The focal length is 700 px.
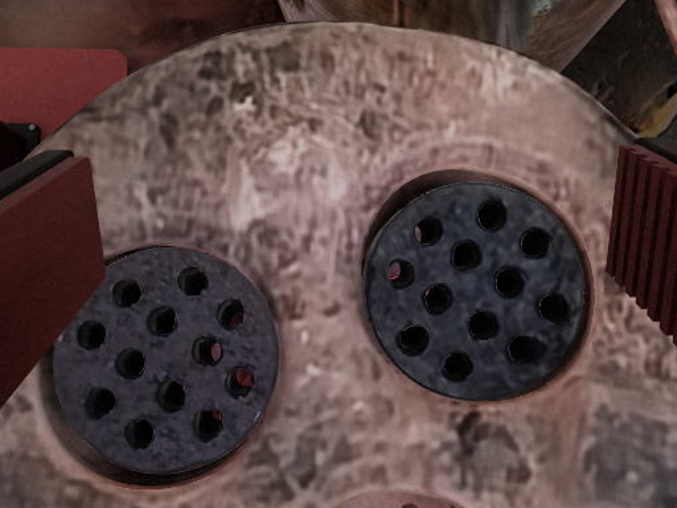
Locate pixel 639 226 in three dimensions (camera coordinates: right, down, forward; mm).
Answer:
(44, -4, 103)

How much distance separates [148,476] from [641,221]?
1.005 feet

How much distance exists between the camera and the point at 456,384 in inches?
12.67

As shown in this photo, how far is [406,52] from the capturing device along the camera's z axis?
12.85 inches

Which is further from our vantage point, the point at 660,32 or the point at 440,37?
the point at 660,32

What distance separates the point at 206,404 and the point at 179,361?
22 mm

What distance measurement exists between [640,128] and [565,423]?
0.68m

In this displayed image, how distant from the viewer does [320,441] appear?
317 mm

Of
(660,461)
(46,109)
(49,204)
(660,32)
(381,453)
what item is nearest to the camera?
(49,204)

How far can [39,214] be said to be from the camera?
92mm

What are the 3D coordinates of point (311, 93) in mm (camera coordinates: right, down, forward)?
(-13, -75, 323)

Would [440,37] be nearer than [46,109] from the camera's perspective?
Yes

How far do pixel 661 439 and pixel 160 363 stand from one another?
216mm

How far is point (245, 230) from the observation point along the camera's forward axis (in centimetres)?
32.6

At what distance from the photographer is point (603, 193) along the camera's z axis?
0.33 metres

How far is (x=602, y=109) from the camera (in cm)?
32.1

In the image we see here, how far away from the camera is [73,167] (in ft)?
0.34
